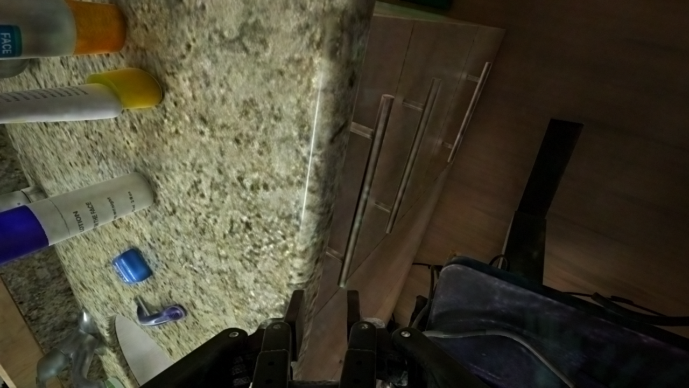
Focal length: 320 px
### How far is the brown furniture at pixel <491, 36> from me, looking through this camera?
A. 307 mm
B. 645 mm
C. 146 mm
B. 645 mm

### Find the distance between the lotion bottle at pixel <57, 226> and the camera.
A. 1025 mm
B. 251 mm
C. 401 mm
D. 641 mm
B. 251 mm

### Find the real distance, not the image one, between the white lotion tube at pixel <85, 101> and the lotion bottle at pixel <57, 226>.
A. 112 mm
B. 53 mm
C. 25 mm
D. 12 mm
A. 112 mm

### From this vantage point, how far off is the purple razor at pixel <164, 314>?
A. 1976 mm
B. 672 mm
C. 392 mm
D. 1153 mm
C. 392 mm

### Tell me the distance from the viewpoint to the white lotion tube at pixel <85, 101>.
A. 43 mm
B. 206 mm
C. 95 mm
B. 206 mm

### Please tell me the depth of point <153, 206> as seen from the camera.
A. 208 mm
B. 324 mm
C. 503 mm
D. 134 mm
B. 324 mm

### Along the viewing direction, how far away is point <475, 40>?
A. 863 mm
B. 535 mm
B. 535 mm

